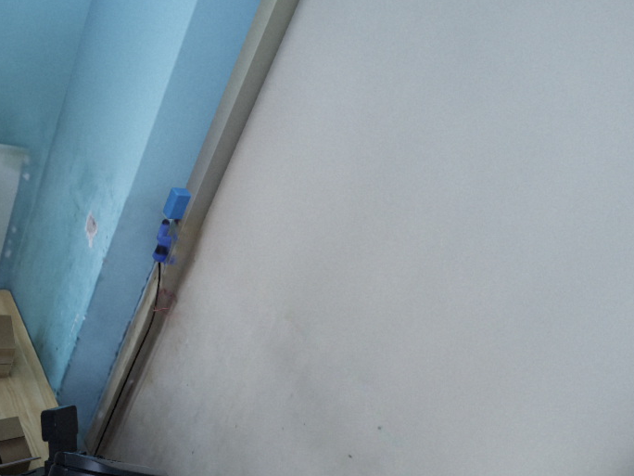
Out of point (216,32) and point (602,266), which is closer in?
Point (602,266)
Depth estimate for the blue lumpy fixture @ (158,252), please.
Approx. 112.1 cm
I want to know how far point (55,33) is from the camera.
Approx. 116.7 cm
What is the distance between the camera and point (310,90)?
Approx. 94.5 cm
Depth to point (621,316), please.
Approx. 62.2 cm
Give an estimate of the distance between the blue lumpy fixture @ (158,252) and point (9,203).
Approx. 47.0 cm
